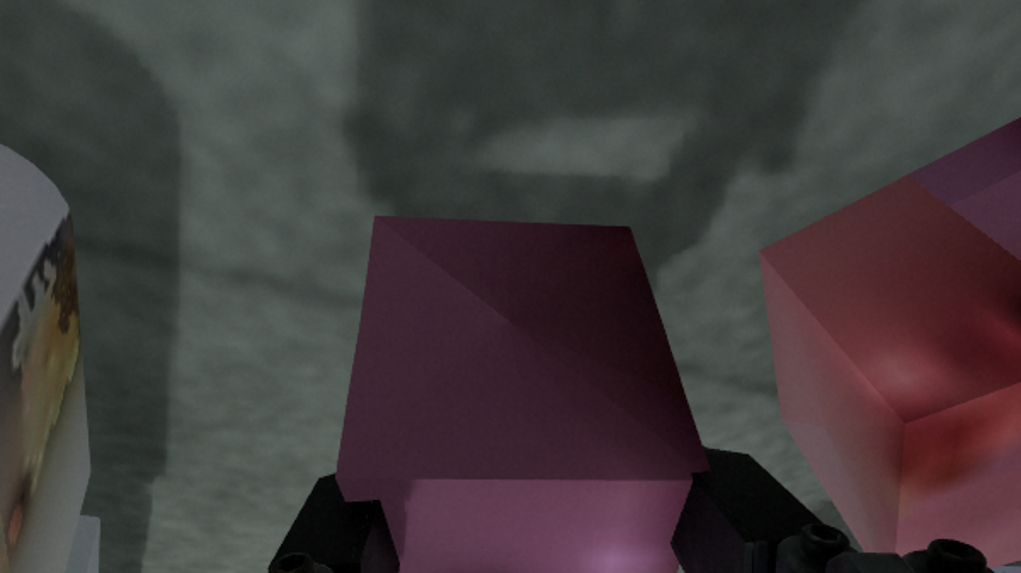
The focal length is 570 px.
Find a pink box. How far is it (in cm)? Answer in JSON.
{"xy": [504, 402], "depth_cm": 10.1}
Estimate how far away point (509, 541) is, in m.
0.105
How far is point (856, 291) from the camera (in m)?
0.138
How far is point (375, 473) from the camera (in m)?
0.089
